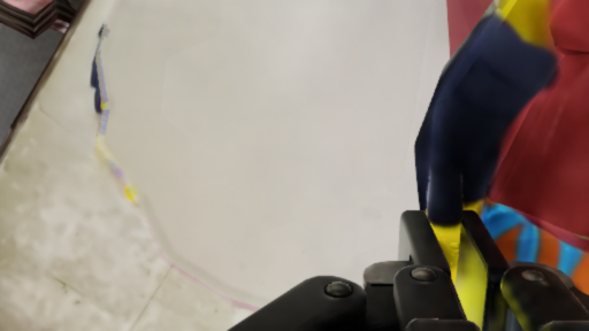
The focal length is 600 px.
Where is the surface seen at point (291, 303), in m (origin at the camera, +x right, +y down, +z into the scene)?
(-0.001, 0.026, 0.112)

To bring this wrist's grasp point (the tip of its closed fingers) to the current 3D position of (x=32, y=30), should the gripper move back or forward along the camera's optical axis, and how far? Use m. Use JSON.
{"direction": "forward", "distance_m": 0.380}

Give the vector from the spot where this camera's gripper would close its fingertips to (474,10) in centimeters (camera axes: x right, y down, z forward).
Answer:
(2.9, -8.0, 6.2)

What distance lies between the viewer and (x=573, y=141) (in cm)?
15.8

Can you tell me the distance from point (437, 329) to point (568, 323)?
0.02 m

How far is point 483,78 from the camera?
0.526 feet

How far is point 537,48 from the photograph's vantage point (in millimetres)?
158

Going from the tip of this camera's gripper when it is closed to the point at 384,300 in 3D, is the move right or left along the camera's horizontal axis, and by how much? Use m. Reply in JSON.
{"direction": "left", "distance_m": 0.021}

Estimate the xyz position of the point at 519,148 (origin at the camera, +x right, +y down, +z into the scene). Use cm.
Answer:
(6.0, -0.4, 16.0)

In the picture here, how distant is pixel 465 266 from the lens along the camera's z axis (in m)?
0.15

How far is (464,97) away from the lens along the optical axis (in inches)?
6.34

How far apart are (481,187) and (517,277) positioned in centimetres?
4.7

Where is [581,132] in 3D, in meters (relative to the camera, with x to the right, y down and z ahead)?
(0.076, -0.009, 0.158)

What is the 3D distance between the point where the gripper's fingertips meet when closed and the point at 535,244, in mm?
29

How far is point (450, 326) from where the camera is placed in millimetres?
97

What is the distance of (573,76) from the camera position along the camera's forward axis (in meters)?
0.16

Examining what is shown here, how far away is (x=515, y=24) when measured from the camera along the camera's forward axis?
0.515 ft

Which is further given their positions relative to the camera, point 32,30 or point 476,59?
point 32,30

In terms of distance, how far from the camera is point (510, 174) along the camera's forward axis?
159 millimetres

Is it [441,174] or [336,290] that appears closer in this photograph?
[336,290]

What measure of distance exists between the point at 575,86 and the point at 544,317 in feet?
0.25

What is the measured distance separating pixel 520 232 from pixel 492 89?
4.1 centimetres

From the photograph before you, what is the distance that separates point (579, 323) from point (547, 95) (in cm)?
7.9

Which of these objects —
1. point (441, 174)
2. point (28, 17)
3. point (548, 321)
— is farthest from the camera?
point (28, 17)

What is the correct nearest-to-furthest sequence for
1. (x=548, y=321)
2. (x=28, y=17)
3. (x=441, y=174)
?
(x=548, y=321), (x=441, y=174), (x=28, y=17)

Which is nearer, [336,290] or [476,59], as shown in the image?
[336,290]

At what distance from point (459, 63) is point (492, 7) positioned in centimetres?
1.7
